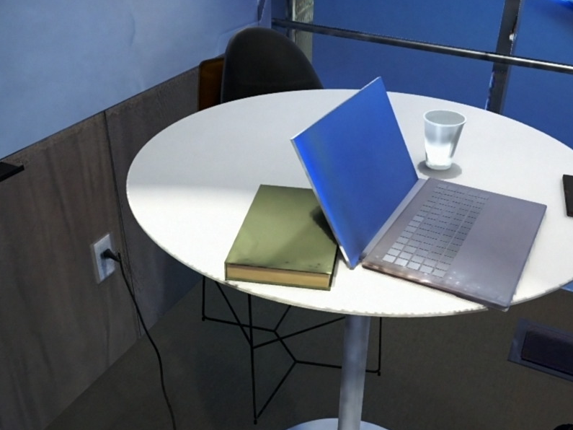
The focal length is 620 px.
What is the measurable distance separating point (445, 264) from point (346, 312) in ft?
0.56

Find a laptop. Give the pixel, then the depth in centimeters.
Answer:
(485, 243), 92.2 centimeters

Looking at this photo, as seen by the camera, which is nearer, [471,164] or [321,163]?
[321,163]

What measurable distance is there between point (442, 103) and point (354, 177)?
2.155ft

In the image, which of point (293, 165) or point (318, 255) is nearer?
point (318, 255)

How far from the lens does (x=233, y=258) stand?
854 millimetres

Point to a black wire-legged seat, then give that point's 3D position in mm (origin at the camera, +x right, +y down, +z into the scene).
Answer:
(274, 392), at (-37, 578, 2037)

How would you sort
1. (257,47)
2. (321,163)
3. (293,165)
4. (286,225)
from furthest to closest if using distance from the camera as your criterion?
(257,47)
(293,165)
(286,225)
(321,163)

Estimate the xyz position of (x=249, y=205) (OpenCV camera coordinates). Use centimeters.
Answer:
(-6.3, -1.5, 104.1)

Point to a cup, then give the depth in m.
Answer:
(447,132), 1.113 m

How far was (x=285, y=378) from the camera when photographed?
2.09 meters

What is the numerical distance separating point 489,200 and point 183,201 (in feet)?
1.70

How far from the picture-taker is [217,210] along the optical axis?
40.48 inches

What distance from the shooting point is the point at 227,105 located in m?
1.45

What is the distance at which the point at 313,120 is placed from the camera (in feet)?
4.50

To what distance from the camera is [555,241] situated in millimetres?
951

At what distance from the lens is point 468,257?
2.917 feet

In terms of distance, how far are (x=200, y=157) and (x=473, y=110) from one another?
0.67 meters

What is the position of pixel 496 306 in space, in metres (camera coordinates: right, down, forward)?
(0.273, 0.120, 0.802)

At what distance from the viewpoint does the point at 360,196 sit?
92.7 centimetres

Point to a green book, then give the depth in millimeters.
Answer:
[289,253], 865 millimeters
